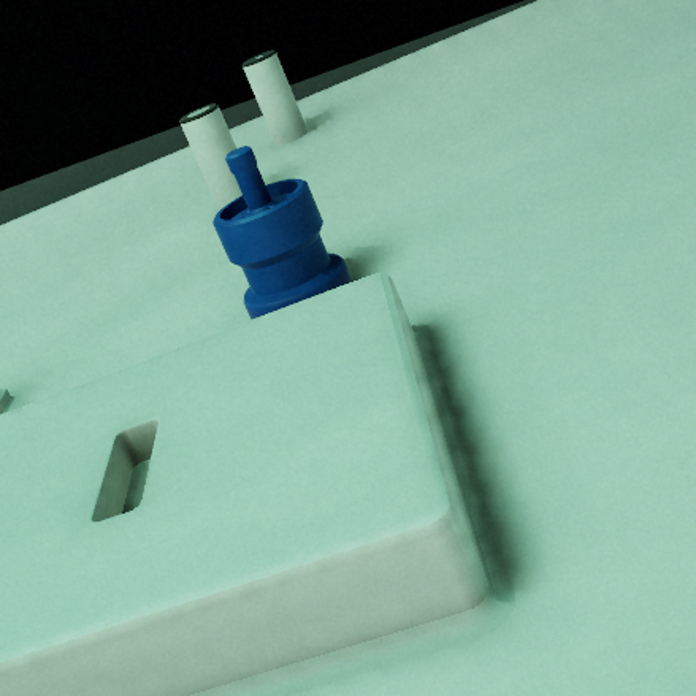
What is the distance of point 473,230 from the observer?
0.146 m

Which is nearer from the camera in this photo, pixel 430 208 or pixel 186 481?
pixel 186 481

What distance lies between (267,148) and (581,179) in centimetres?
10.3

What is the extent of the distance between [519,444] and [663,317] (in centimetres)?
2.1

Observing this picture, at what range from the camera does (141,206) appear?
0.234 meters

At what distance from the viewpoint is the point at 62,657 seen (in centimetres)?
7.9

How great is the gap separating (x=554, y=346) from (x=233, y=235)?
0.148 ft

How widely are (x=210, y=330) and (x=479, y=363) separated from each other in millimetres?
49

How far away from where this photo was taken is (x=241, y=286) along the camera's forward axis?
16.1 centimetres

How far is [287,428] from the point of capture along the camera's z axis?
95mm

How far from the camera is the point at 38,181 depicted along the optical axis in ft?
1.177

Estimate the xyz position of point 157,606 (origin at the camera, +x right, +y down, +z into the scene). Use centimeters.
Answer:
(-1.4, 1.8, 7.8)

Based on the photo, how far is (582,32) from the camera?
0.220 meters

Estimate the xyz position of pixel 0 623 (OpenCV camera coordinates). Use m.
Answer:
(-0.027, 0.021, 0.083)

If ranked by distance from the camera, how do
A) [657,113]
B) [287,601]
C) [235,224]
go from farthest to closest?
1. [657,113]
2. [235,224]
3. [287,601]

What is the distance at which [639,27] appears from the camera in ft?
0.678
